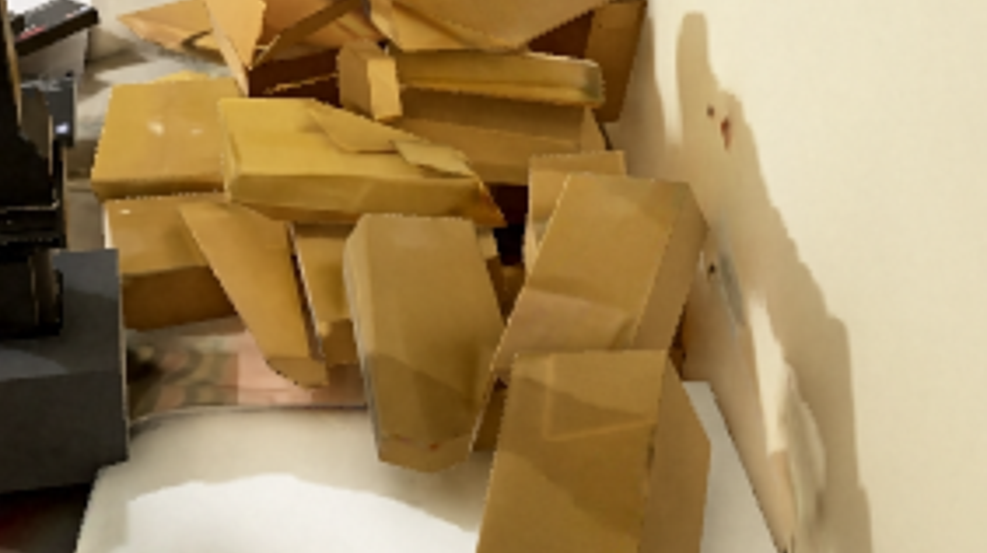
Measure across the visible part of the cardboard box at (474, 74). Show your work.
Physical span: about 22.9 cm
Edges: (339, 84), (598, 65)
Span in pixels = sqrt((598 - 339)^2 + (84 - 65)^2) = 260 px
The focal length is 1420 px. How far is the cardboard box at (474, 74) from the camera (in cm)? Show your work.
Distance from the camera = focal length * physical span / span in pixels = 1420 * 22.9 / 260 = 125.1 cm
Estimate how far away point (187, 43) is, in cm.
154.3
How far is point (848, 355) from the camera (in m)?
0.845
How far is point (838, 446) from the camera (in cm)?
86.2
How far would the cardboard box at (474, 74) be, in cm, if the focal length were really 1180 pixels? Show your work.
Distance from the camera = focal length * physical span / span in pixels = 1180 * 22.9 / 260 = 103.9 cm
